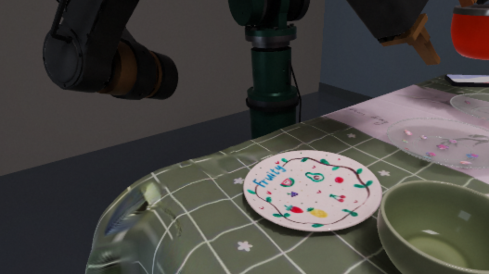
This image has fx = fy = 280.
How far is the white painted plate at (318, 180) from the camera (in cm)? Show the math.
Actual size ≈ 14.1 cm
Opposite edges: (243, 190), (382, 190)
Size in pixels = 382 - 243 = 139 px
Distance from the camera = focal length * actual size / size in pixels = 280 * 14.1 / 139 = 28.4 cm
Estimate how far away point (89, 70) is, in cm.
29.1
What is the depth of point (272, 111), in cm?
70.8
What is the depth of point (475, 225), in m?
0.22
